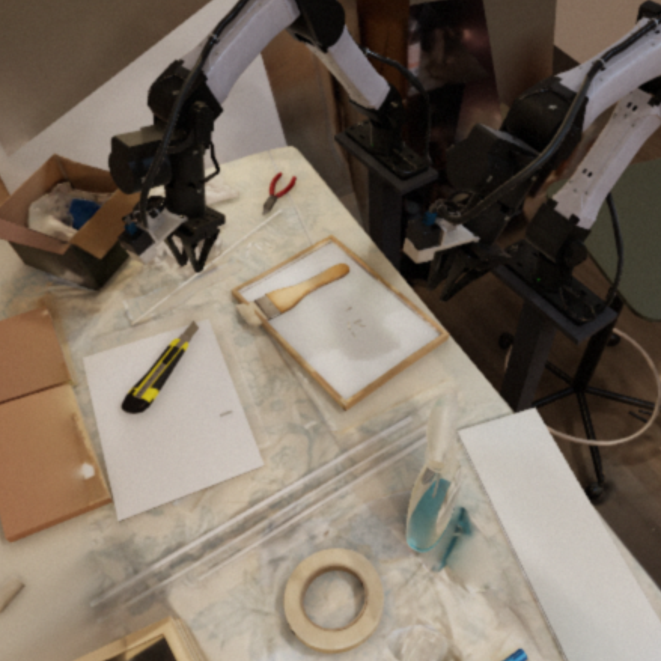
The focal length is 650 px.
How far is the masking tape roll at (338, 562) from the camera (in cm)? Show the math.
Actual span: about 12.3 cm
Edges: (333, 548), (333, 653)
Span in the image = 653 - 548 = 105 px
Distance = focal length * actual span / span in the image = 650 * 12.3 / 105 = 76.1 cm
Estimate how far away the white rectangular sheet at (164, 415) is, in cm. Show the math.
Actual span: about 19.5 cm
Edges: (100, 439), (234, 389)
Span in the image = sqrt((234 - 100)^2 + (439 - 389)^2) = 143 px
Distance = focal length * actual span / span in the image = 650 * 19.5 / 143 = 88.6 cm
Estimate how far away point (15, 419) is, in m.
0.915
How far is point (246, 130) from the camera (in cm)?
179.8
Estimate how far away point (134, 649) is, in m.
0.702
